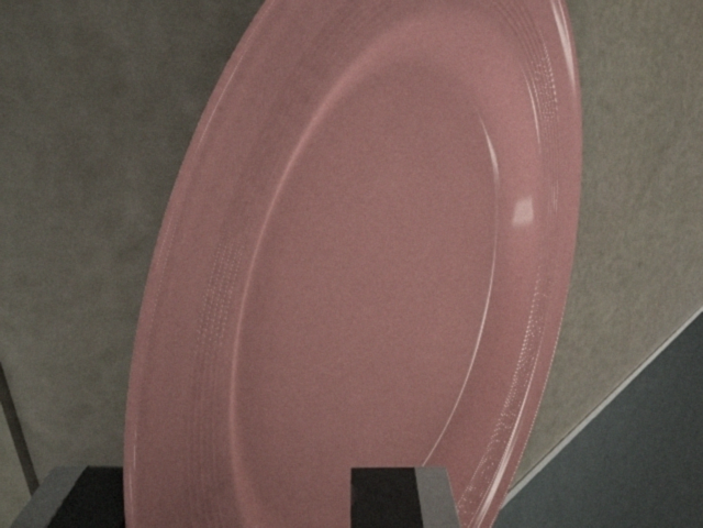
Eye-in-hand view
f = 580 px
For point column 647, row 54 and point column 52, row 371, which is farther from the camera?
point column 647, row 54
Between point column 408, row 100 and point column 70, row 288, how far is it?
8.9 cm
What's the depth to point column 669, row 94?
30.7 cm
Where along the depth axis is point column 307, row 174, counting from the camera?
12.0 cm
